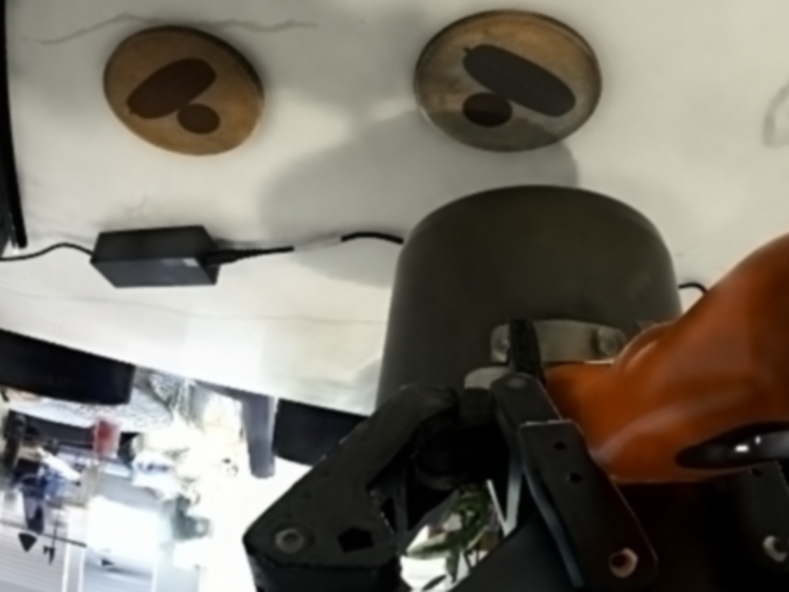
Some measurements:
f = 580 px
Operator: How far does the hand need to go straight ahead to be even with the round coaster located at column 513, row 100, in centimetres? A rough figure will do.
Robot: It's 17 cm.
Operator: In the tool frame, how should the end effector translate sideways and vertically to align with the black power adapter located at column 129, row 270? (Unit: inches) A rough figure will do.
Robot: It's 12 in to the left and 2 in down.
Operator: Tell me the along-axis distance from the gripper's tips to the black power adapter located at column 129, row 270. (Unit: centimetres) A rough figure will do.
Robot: 26 cm more.
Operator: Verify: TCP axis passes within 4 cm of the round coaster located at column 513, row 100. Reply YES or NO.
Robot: NO
